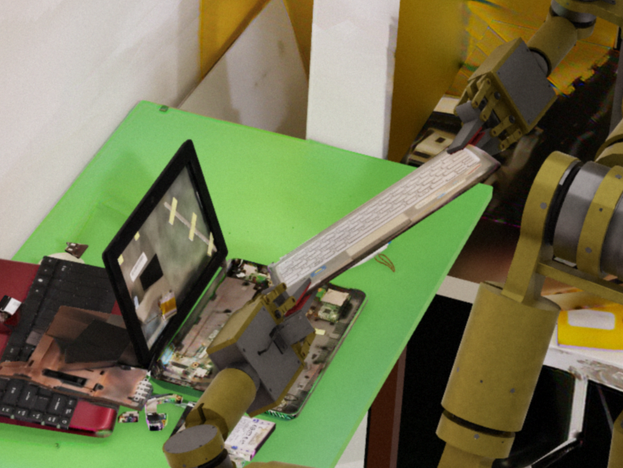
Estimate the distance between the camera and the yellow envelope near (578, 325).
approximately 388 cm
Please tell me whether the point at (157, 324) or the point at (499, 393) is farther from the camera.
the point at (157, 324)
How far is the point at (499, 393) away from the yellow envelope near (578, 325)?
approximately 124 cm
Please tell me the depth of the small circuit board near (160, 421) as seen from the camera.
approximately 327 cm
the depth at the point at (609, 246)?
approximately 259 cm
What's the distance from my viewpoint to the point at (117, 264)?
approximately 327 cm
Depth to the point at (190, 362), please.
approximately 336 cm
For this image, determine the depth of the point at (567, 32).
approximately 353 cm
